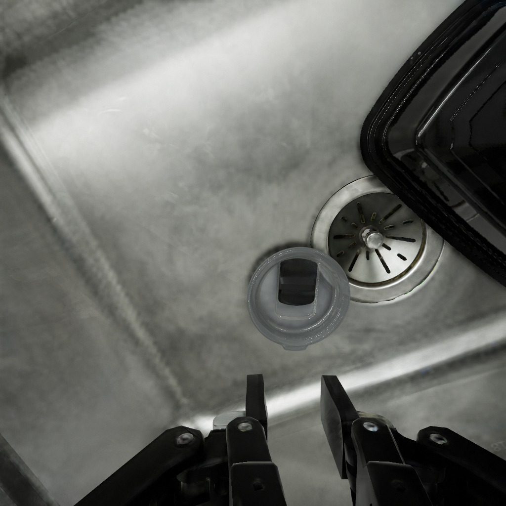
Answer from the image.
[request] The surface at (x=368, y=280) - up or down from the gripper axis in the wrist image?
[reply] up
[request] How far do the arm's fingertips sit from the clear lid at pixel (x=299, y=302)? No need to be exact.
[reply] 14 cm
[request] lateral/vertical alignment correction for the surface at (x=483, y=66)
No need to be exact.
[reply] right by 12 cm, then up by 17 cm
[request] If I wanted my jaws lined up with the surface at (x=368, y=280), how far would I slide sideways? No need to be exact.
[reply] right by 9 cm
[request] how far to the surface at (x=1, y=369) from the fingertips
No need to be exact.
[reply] 18 cm
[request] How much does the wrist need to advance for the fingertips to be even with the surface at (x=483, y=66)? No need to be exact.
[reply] 6 cm
